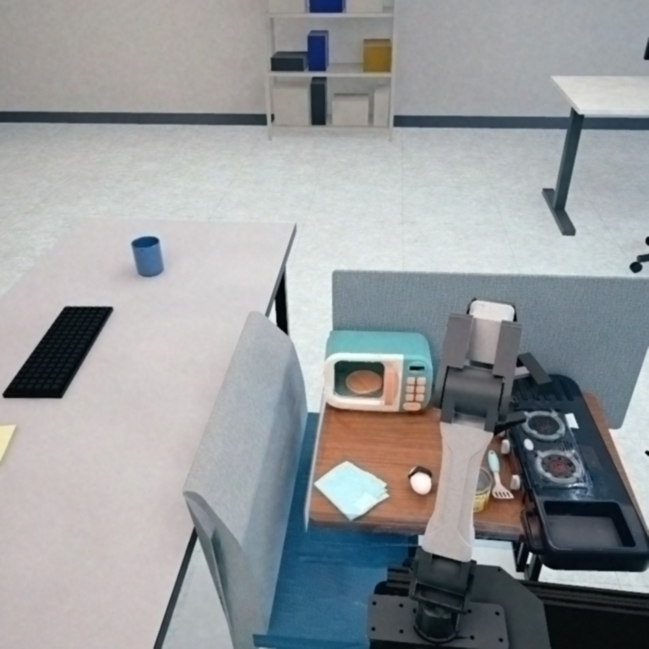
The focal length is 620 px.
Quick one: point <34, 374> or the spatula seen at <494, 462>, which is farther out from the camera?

point <34, 374>

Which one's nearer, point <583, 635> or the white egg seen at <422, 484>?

point <583, 635>

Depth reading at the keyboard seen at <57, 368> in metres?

around 1.4 m

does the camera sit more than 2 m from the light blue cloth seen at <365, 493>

no

